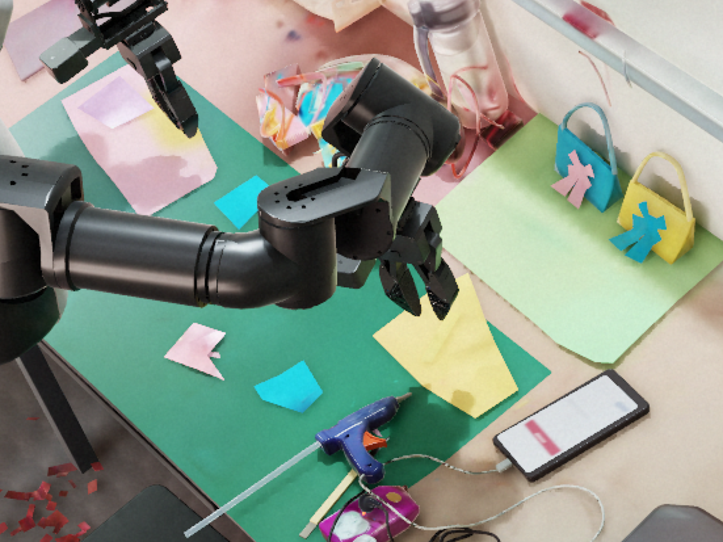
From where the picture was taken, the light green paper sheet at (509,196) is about 3.43m away.
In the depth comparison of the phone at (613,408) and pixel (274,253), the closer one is pixel (274,253).
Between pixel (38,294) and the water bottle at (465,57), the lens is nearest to pixel (38,294).
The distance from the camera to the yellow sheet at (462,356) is 3.27m.
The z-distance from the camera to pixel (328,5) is 3.76m.
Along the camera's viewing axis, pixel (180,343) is 3.40m out.
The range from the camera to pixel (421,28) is 3.42m.
